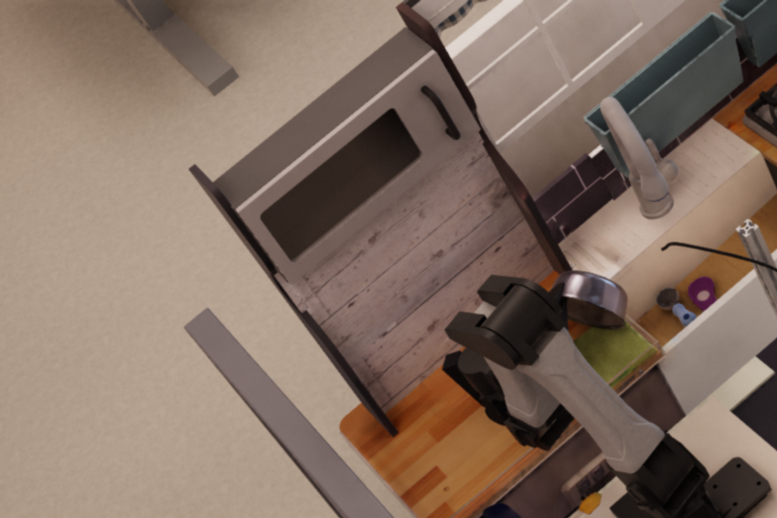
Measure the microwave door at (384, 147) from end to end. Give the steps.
True size ≈ 32.1 cm
Endpoints: (263, 247), (457, 89)
Size in the image = √((457 − 263)² + (247 − 89)²) = 250 px
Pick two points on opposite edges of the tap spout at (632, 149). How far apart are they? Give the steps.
True size ≈ 15.6 cm
Endpoints: (604, 98), (660, 199)
Size in the image = √((660 − 604)² + (199 − 98)²) = 115 px
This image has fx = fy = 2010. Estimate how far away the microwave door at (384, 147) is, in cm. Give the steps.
Distance from the camera = focal length × true size / size in the image = 2010 × 32.1 / 250 = 258.1 cm
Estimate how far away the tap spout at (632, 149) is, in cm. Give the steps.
Distance from the camera = focal length × true size / size in the image = 2010 × 15.6 / 115 = 272.7 cm
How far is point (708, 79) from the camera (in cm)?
286.2
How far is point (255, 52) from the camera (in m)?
4.389
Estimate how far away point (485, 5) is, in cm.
418.3
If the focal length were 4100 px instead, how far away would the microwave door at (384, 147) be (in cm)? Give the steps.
Distance from the camera = focal length × true size / size in the image = 4100 × 32.1 / 250 = 526.4 cm
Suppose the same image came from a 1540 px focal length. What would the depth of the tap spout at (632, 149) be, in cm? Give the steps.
Distance from the camera = focal length × true size / size in the image = 1540 × 15.6 / 115 = 208.9 cm
